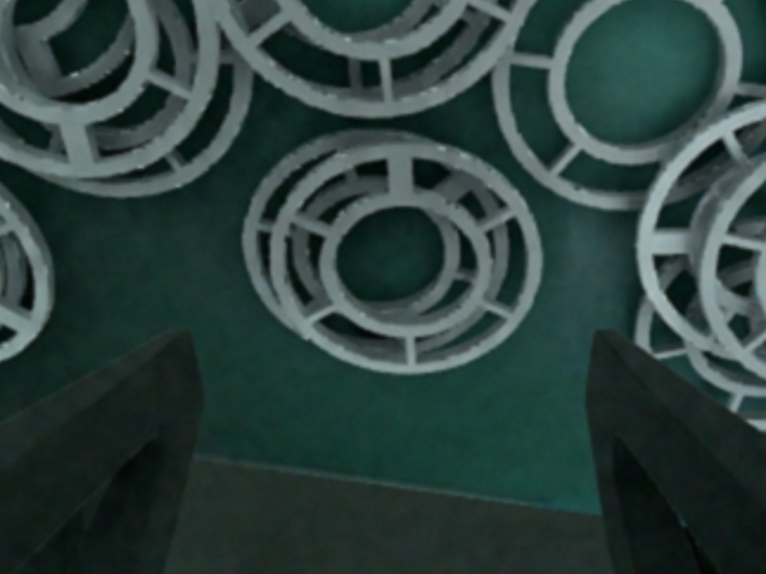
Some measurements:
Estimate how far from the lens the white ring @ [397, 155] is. 11.8 cm
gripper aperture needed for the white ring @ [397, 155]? 5.2 cm
